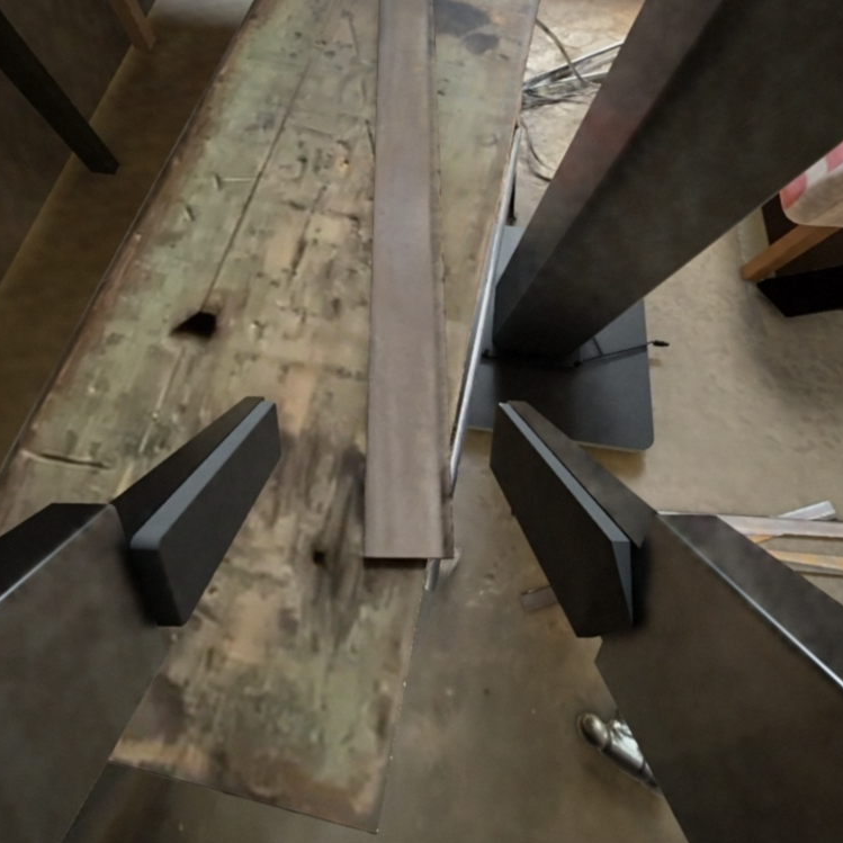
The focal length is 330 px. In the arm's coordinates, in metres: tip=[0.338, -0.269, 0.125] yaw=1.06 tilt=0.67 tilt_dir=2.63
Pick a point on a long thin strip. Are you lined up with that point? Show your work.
Long thin strip: pixel (400, 177)
Where the gripper would land if lowered vertically: (384, 456)
Error right in the picture: about 0.005 m
Error up in the picture: about 0.129 m
Picture right, in the arm's axes = (cos(yaw), sin(yaw)) = (cos(1.06), sin(1.06)) = (0.489, 0.872)
Picture up, in the arm's axes = (-sin(yaw), cos(yaw)) = (-0.872, 0.489)
Move = error right * picture right + error up * picture up = 0.005 * (0.489, 0.872) + 0.129 * (-0.872, 0.489) = (-0.110, 0.067) m
Target = tip + move = (0.338, -0.269) + (-0.110, 0.067) = (0.228, -0.202) m
Distance to move = sqrt((-0.110)^2 + 0.067^2) = 0.129 m
Lined up (within 0.02 m)? 0.129 >= 0.02, so no
